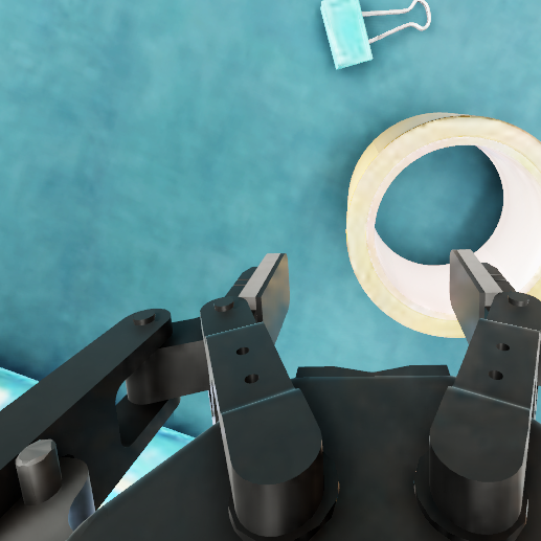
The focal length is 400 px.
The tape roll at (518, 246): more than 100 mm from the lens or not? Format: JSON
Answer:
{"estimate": true}
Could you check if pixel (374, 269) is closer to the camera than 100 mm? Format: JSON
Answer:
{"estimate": false}
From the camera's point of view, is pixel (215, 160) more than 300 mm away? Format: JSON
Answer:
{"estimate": false}
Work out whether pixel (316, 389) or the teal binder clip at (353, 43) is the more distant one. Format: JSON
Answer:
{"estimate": "teal binder clip at (353, 43)"}
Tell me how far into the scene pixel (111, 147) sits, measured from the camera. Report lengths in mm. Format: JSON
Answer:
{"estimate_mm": 238}
